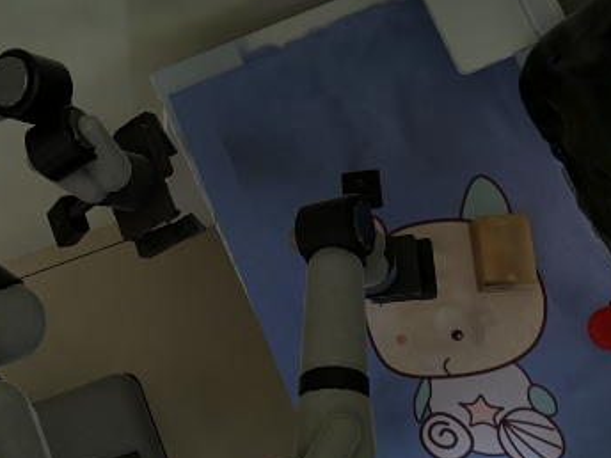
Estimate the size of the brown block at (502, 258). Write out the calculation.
True size ~ 9.1 cm
Edges: (497, 215), (507, 290)
Apparent size = sqrt((507 - 497)**2 + (290 - 215)**2) = 76 px
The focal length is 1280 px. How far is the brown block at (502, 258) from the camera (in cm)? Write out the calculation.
Depth = focal length * true size / apparent size = 1280 * 9.1 / 76 = 153.3 cm
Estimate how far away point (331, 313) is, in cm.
115.3
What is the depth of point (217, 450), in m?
2.233
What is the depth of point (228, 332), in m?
2.283
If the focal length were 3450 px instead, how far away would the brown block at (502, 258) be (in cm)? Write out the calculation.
Depth = focal length * true size / apparent size = 3450 * 9.1 / 76 = 413.1 cm
